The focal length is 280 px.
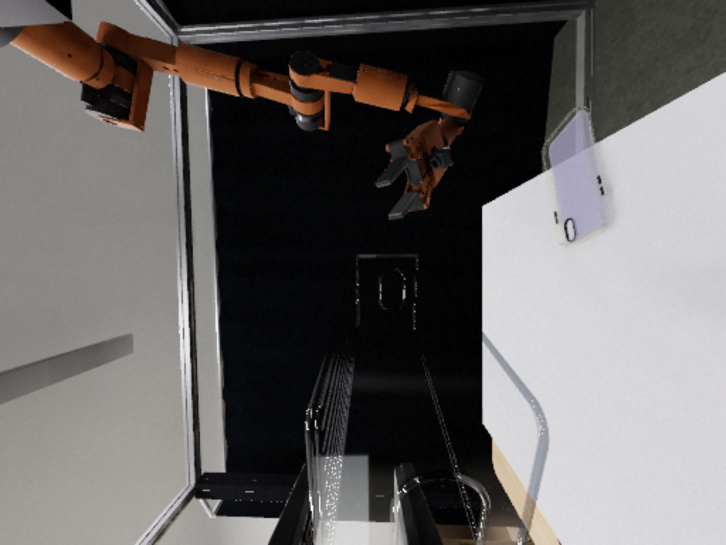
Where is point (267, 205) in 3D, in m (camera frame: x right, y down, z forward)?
(-0.544, -0.383, 1.564)

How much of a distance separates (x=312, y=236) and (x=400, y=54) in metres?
1.076

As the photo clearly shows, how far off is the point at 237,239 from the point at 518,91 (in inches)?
67.82

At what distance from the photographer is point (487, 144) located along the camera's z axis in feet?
4.984

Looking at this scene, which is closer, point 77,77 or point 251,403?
point 77,77

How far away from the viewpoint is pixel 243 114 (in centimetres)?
152.1

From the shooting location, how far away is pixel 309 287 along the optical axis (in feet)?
5.258

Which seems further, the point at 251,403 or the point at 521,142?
the point at 251,403

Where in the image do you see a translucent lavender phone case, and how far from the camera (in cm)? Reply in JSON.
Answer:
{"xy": [577, 156], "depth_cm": 32.1}

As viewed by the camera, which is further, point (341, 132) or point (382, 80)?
point (341, 132)

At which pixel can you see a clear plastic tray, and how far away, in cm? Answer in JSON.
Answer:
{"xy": [448, 405], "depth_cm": 8.9}

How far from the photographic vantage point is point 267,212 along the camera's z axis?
157.6cm

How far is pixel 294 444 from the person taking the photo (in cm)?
161.7

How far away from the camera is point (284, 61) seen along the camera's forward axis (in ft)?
4.899

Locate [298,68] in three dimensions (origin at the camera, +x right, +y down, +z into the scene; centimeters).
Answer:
(-11.8, -37.2, 50.3)

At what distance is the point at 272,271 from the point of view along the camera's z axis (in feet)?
5.207

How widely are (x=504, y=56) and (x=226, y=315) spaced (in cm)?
204.8

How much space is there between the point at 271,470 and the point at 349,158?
1.871m

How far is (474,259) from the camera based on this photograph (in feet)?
5.299
